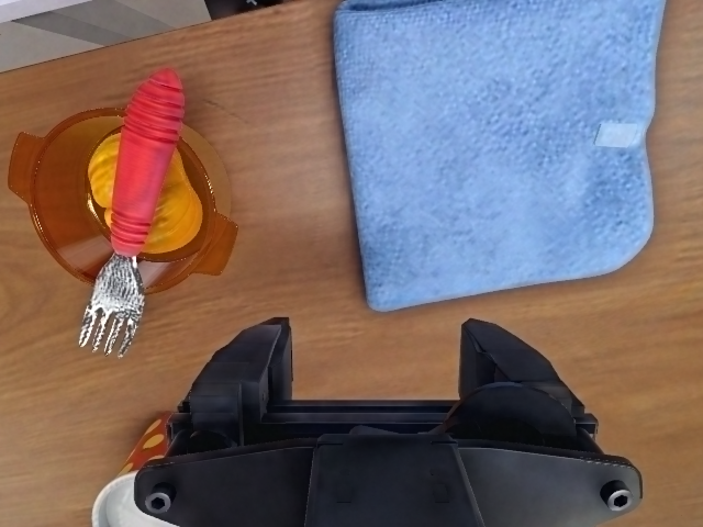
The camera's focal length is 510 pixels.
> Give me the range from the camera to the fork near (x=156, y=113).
20.3cm
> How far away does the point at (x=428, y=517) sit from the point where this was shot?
7.8cm
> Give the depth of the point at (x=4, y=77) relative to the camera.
25.3cm
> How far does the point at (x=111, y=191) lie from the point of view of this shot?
23.5cm
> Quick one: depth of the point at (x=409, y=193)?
24.9cm
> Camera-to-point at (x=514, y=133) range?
24.2cm
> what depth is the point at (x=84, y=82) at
25.3cm
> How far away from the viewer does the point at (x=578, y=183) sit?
24.7cm
